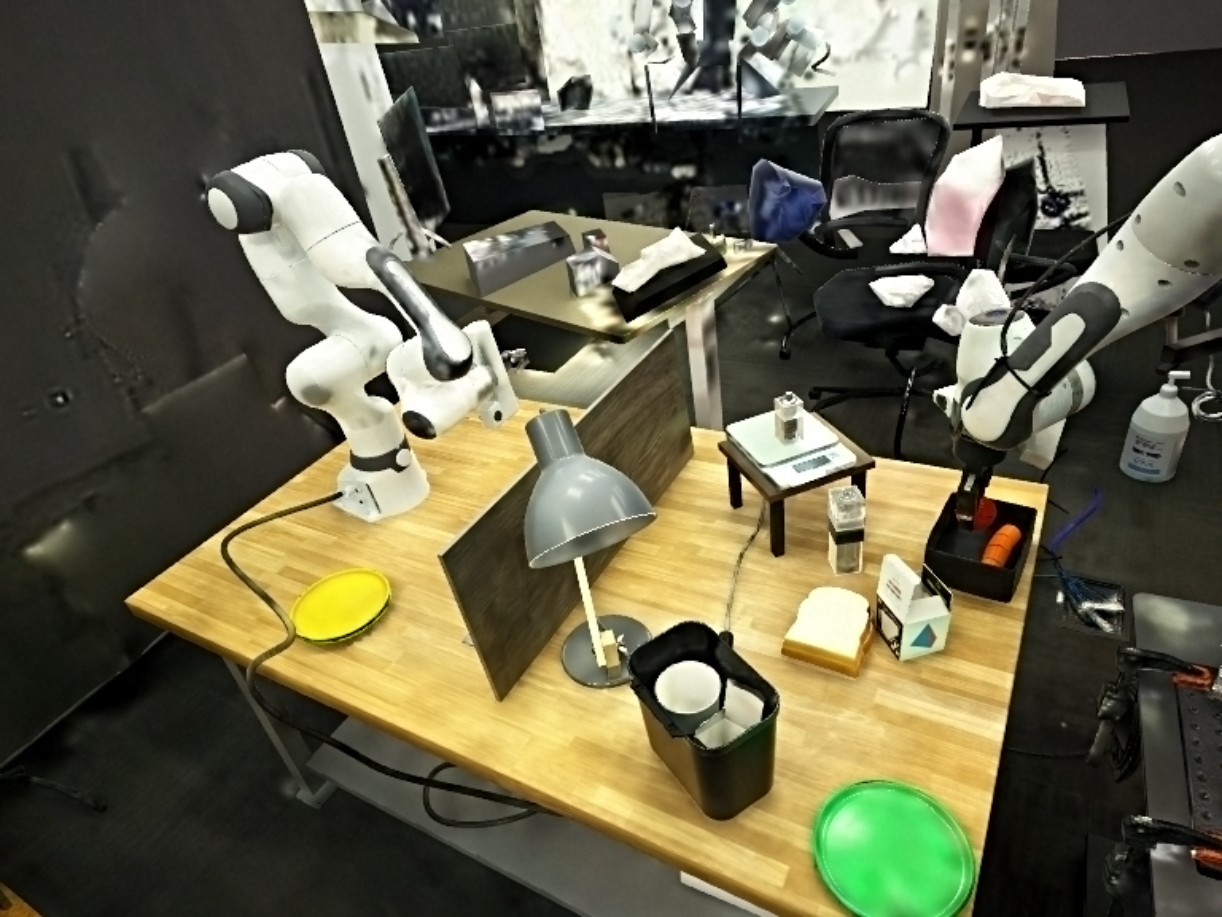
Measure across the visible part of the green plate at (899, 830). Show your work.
True span ~ 17.8 cm
Opposite edges: (813, 848), (972, 848)
Span in pixels = 972 - 813 = 159 px
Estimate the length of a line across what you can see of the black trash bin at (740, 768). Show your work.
True span ~ 23.6 cm
Opposite edges: (650, 640), (769, 789)
Span in pixels = sqrt((769 - 650)**2 + (789 - 640)**2) = 191 px
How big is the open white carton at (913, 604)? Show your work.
True span ~ 12.7 cm
Opposite edges: (909, 658), (916, 571)
Span in pixels = sqrt((916 - 909)**2 + (658 - 571)**2) = 87 px
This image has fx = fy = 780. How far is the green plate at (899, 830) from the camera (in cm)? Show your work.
Distance = focal length * true span / span in pixels = 780 * 17.8 / 159 = 87.3 cm
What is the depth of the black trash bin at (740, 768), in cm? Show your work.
Distance = focal length * true span / span in pixels = 780 * 23.6 / 191 = 96.4 cm
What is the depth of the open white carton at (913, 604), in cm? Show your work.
Distance = focal length * true span / span in pixels = 780 * 12.7 / 87 = 113.9 cm
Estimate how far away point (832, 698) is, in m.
1.111
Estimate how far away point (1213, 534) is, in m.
2.243
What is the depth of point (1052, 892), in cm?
152.1
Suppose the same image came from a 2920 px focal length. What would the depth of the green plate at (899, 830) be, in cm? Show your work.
Distance = focal length * true span / span in pixels = 2920 * 17.8 / 159 = 326.9 cm
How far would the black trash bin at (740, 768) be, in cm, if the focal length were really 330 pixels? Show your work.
Distance = focal length * true span / span in pixels = 330 * 23.6 / 191 = 40.8 cm
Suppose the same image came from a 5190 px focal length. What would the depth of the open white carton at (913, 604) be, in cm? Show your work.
Distance = focal length * true span / span in pixels = 5190 * 12.7 / 87 = 757.6 cm
